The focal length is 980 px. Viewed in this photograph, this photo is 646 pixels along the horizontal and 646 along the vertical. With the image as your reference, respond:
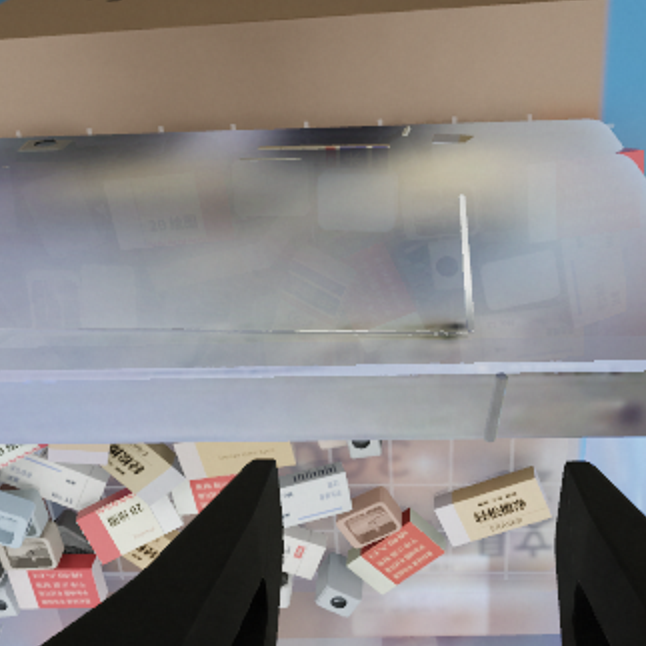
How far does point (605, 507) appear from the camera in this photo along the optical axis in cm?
9.8

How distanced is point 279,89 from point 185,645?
339 millimetres

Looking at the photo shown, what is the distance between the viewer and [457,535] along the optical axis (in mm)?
473

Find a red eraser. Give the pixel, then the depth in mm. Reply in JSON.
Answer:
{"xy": [49, 589], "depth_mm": 491}

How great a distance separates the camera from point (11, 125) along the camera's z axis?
0.409 metres

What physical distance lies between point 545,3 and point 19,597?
0.372 meters

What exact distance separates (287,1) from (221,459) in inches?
7.78

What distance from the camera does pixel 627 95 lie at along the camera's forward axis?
383mm

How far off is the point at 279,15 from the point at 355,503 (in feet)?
0.740

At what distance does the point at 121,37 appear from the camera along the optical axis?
0.389 m

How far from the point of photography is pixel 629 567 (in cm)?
8.4

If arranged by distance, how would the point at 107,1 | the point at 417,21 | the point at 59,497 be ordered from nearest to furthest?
the point at 417,21 < the point at 107,1 < the point at 59,497

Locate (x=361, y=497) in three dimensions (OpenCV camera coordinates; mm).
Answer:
(19, 86, 476)

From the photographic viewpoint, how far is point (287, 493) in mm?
460

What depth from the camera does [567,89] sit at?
384mm

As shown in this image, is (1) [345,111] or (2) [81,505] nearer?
(1) [345,111]

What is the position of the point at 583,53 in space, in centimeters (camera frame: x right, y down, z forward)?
(9.8, -10.1, 37.8)

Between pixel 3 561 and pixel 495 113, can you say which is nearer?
pixel 495 113

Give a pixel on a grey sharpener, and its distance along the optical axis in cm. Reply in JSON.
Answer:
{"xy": [337, 583], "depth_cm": 47.8}
